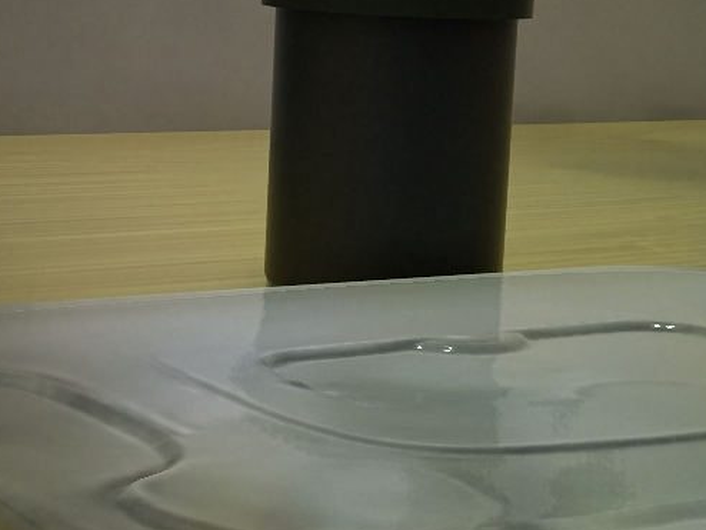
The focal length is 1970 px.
Work out how far pixel (382, 29) is from the camera's viewpoint. Reply in plain English.
Answer:
Seen from the camera, pixel (382, 29) lies at a depth of 426 millimetres.
How much farther from the camera is pixel (340, 152) than pixel (285, 347)? Reply in plain English.
Answer:
The distance from the camera to pixel (340, 152) exceeds that to pixel (285, 347) by 100 millimetres.
Figure out whether pixel (599, 386) or pixel (399, 445) is nearer the camera. Reply in plain English.
Answer:
Of pixel (399, 445) and pixel (599, 386), the lower depth value goes to pixel (399, 445).
